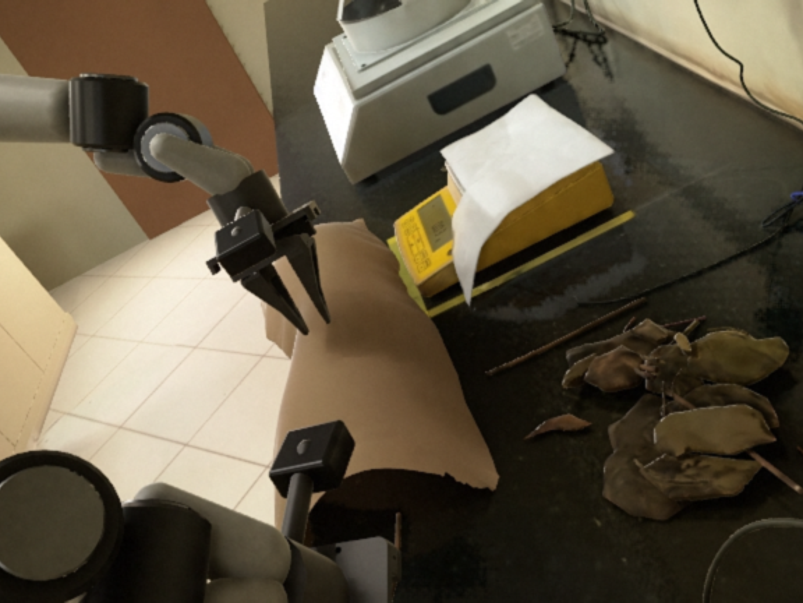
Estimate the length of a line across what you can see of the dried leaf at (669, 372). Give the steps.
True size ≈ 3.6 cm
Endpoints: (646, 388), (687, 361)
Size in pixels = √((687 − 646)² + (388 − 361)²) = 49 px
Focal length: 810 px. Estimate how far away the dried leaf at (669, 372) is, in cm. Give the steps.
Depth = focal length × true size / size in pixels = 810 × 3.6 / 49 = 59.5 cm
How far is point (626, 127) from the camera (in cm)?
97.6
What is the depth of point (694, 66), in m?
1.006
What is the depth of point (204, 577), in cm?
38.4
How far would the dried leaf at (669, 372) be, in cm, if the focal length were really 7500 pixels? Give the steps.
Depth = focal length × true size / size in pixels = 7500 × 3.6 / 49 = 551.0 cm
